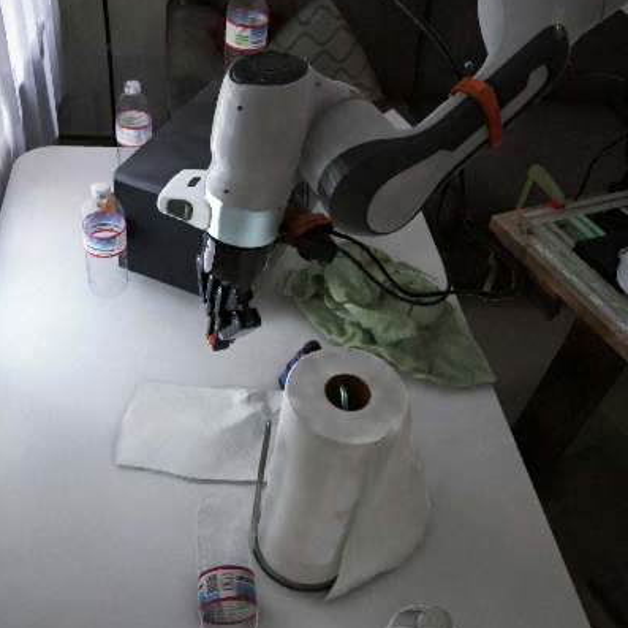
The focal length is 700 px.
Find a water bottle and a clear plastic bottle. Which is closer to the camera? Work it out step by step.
Water bottle: at (108, 241), depth ≈ 103.9 cm
Clear plastic bottle: at (228, 586), depth ≈ 75.0 cm
Depths: 75.0 < 103.9
Closer to the camera: clear plastic bottle
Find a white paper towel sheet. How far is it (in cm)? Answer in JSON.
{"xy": [192, 419], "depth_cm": 96.9}
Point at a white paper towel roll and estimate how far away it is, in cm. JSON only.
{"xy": [326, 510], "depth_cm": 68.6}
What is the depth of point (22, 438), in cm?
94.0
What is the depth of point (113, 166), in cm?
138.6
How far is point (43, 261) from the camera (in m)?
1.184
